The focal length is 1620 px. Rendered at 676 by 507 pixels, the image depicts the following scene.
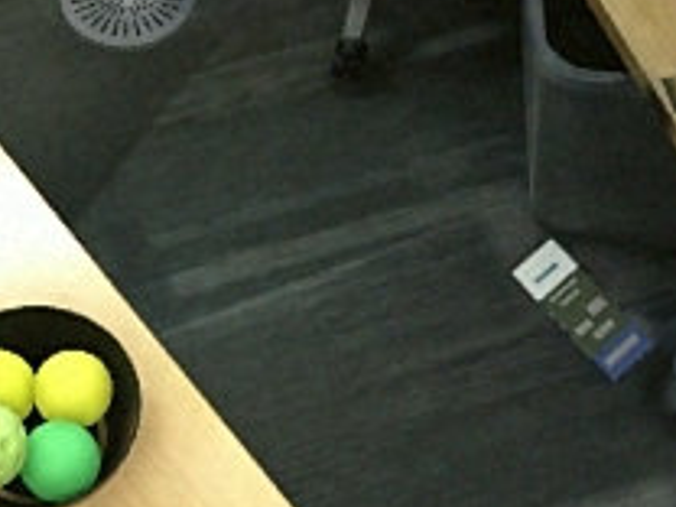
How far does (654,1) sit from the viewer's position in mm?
1681

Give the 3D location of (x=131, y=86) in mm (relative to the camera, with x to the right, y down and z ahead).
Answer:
(-319, -259, 2482)

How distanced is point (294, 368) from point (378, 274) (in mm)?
193

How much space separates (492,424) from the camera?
7.273 feet

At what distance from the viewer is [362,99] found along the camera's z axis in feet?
8.14

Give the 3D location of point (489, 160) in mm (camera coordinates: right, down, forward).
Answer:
(223, -138, 2430)

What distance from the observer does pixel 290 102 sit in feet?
8.12

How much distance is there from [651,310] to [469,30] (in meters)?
0.54

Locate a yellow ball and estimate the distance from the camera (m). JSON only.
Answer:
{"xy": [69, 391], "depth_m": 1.196}

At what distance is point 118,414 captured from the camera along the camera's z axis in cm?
124.1

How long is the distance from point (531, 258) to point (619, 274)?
125mm

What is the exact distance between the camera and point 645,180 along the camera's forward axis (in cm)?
217.7

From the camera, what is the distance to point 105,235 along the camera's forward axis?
7.702 feet

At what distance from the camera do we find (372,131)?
8.041ft
